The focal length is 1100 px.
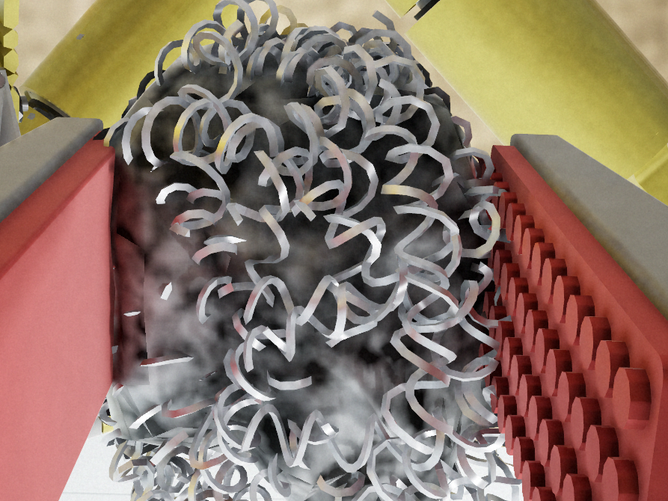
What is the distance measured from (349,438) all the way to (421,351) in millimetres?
10

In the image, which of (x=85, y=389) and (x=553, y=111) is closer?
(x=85, y=389)

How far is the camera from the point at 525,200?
89 millimetres

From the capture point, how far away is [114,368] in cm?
10.0

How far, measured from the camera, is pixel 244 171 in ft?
0.311

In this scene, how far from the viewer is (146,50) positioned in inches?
21.41

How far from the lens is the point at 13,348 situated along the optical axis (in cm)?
6.5

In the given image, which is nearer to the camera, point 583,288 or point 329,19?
point 583,288

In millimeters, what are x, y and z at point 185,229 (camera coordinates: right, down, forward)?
(-12, -2, 91)

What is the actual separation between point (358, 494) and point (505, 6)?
0.457 metres

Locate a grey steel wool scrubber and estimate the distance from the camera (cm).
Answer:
(272,205), 9.3 cm

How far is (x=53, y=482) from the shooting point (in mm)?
78

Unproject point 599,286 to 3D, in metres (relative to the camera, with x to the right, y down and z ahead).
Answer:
(0.016, 0.002, 0.066)

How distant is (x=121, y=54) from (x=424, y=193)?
0.475 meters

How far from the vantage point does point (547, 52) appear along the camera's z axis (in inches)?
20.74

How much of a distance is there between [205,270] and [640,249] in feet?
0.128

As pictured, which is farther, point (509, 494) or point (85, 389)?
point (509, 494)

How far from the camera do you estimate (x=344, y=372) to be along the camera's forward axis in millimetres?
95
